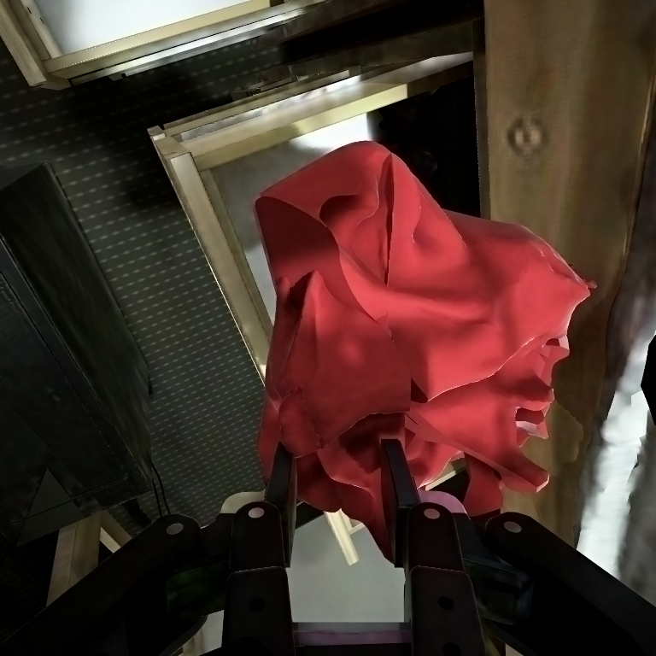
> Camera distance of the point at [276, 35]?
The range from the camera to the point at [276, 35] is 760 mm.
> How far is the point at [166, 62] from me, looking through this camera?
Measured from the camera, the point at [166, 62] is 825 mm away.
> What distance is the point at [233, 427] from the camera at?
The distance between the lens and the point at [233, 427] is 1365 mm.
